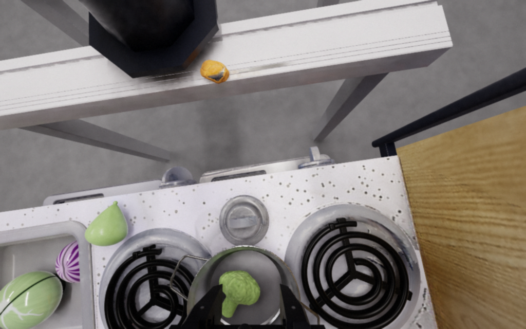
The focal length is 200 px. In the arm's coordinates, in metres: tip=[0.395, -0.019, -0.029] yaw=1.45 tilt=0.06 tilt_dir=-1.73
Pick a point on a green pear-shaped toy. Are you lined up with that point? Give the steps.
Green pear-shaped toy: at (102, 235)
Spot straight below the gripper: (252, 294)
Gap right in the image: about -0.147 m
Gap up in the image: about 0.049 m
Image right, in the arm's axes = (cos(yaw), sin(yaw)) = (cos(1.45), sin(1.45)) = (0.121, 0.993)
Image up, in the arm's axes = (-sin(yaw), cos(yaw)) = (-0.993, 0.121)
Move = gap right * image right + gap up * image up = -0.147 * (0.121, 0.993) + 0.049 * (-0.993, 0.121) = (-0.066, -0.140) m
Goal = tip + move = (0.395, -0.019) + (-0.066, -0.140) = (0.329, -0.159) m
Distance to move = sqrt((-0.066)^2 + (-0.140)^2) = 0.155 m
Lined up (within 0.02 m)? 0.155 >= 0.02, so no
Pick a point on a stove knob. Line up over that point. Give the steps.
Stove knob: at (244, 224)
Spot straight below the gripper: (252, 294)
Gap right in the image: about -0.010 m
Gap up in the image: about 0.056 m
Image right, in the arm's axes = (cos(yaw), sin(yaw)) = (cos(1.45), sin(1.45)) = (0.121, 0.993)
Image up, in the arm's axes = (-sin(yaw), cos(yaw)) = (-0.993, 0.121)
Move = gap right * image right + gap up * image up = -0.010 * (0.121, 0.993) + 0.056 * (-0.993, 0.121) = (-0.057, -0.003) m
Goal = tip + move = (0.395, -0.019) + (-0.057, -0.003) = (0.338, -0.022) m
Distance to move = sqrt((-0.057)^2 + (-0.003)^2) = 0.057 m
Lined up before moving (within 0.02 m)? 0.057 >= 0.02, so no
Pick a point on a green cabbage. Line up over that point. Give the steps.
Green cabbage: at (31, 300)
Spot straight below the gripper: (252, 294)
Gap right in the image: about -0.286 m
Gap up in the image: about -0.046 m
Image right, in the arm's axes = (cos(yaw), sin(yaw)) = (cos(1.45), sin(1.45)) = (0.121, 0.993)
Image up, in the arm's axes = (-sin(yaw), cos(yaw)) = (-0.993, 0.121)
Move = gap right * image right + gap up * image up = -0.286 * (0.121, 0.993) + (-0.046) * (-0.993, 0.121) = (0.011, -0.290) m
Goal = tip + move = (0.395, -0.019) + (0.011, -0.290) = (0.406, -0.309) m
Distance to move = sqrt(0.011^2 + (-0.290)^2) = 0.290 m
Lined up before moving (within 0.02 m)? 0.290 >= 0.02, so no
